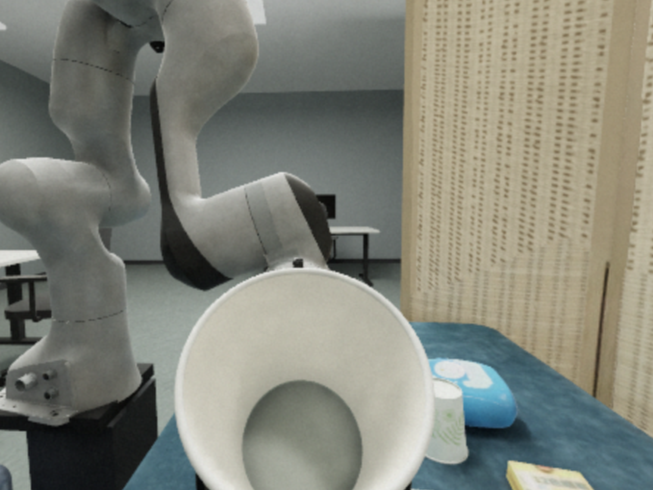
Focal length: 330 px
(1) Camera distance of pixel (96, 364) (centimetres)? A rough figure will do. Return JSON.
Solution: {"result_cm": 48}
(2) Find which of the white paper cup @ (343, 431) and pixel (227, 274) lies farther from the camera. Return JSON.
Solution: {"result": "pixel (227, 274)"}
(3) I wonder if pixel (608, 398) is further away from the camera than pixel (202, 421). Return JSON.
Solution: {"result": true}
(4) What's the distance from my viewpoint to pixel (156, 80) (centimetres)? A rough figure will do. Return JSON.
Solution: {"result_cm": 34}
